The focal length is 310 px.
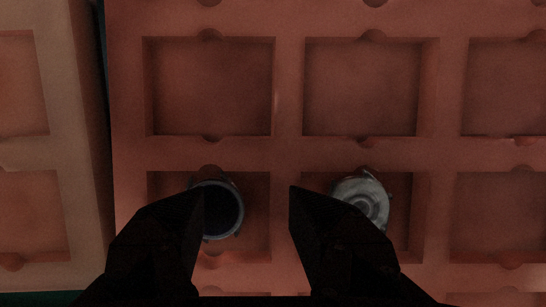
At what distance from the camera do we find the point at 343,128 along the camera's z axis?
215mm

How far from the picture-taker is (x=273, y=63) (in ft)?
0.651

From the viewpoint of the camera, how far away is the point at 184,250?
4.45 inches

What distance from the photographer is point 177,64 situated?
0.197 metres

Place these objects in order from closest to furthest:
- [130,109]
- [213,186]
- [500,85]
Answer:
[130,109] < [213,186] < [500,85]

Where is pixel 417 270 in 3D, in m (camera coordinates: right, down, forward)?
(0.091, 0.075, 0.213)

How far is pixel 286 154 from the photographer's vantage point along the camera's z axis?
19.5cm

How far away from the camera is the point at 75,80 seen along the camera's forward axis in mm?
168

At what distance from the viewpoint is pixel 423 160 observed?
0.204 meters

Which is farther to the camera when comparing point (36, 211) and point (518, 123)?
point (518, 123)

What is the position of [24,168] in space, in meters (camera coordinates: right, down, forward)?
(-0.151, 0.009, 0.174)

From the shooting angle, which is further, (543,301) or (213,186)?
(543,301)

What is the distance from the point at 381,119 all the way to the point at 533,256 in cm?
13.8

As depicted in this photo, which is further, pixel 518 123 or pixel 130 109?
pixel 518 123

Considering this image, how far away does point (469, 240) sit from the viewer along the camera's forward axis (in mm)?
235

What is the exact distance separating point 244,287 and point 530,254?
0.196 metres

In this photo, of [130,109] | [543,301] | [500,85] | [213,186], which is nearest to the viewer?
[130,109]

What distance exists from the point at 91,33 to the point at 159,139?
82 millimetres

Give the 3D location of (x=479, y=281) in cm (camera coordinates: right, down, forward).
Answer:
(13.1, 8.2, 21.9)

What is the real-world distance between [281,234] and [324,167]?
0.051m

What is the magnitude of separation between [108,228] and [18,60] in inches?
4.71

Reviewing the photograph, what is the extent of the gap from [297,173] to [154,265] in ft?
0.391

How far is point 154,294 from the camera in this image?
0.101m
